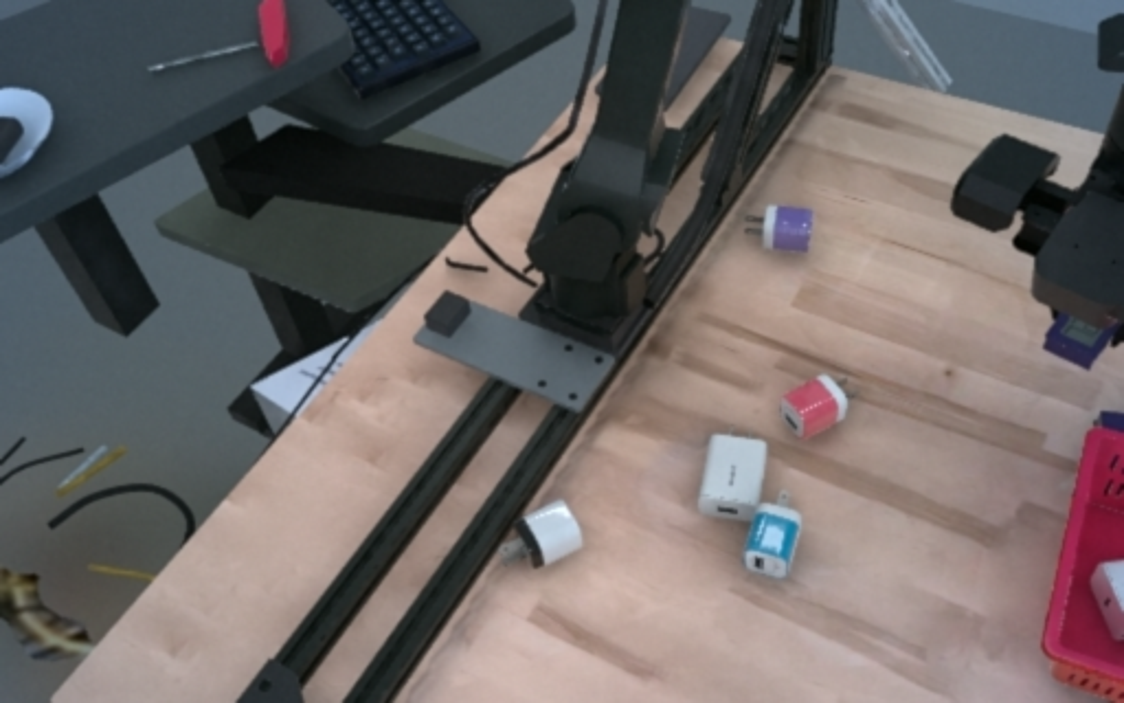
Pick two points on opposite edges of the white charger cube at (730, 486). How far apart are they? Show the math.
Real span ~ 5.5 cm
Edge pixels: (725, 518), (739, 437)
Span in pixels = sqrt((739 - 725)**2 + (518 - 437)**2) = 82 px
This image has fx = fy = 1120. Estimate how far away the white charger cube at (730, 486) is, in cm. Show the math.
Distance = focal length * real span / span in pixels = 1120 * 5.5 / 82 = 75.1 cm
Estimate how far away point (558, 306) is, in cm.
79.5
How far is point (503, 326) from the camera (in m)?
0.819
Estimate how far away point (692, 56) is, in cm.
102.3
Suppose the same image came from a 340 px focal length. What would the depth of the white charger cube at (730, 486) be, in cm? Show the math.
Distance = focal length * real span / span in pixels = 340 * 5.5 / 82 = 22.8 cm
